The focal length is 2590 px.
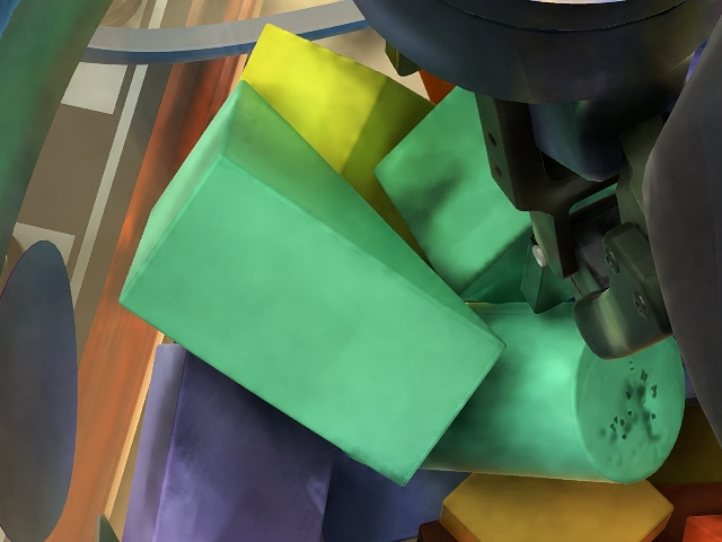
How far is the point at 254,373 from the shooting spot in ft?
1.73

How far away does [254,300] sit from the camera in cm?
52.3

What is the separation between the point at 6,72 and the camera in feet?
1.64

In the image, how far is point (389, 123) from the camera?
0.57 metres

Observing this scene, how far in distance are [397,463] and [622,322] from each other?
8.4 cm

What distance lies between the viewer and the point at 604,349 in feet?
1.60

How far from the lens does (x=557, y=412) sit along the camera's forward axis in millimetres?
534

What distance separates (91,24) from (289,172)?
51 millimetres

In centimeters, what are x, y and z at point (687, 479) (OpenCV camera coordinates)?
(7.4, 4.7, 58.7)

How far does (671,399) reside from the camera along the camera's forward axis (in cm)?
55.5

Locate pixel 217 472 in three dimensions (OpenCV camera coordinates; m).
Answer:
(-0.031, 0.043, 0.551)

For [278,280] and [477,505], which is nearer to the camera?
[278,280]

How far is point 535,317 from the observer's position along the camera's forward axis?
550 millimetres

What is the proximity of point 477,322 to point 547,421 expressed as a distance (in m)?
0.03

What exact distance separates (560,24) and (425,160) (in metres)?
0.17

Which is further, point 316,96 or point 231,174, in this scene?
point 316,96

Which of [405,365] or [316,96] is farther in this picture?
[316,96]
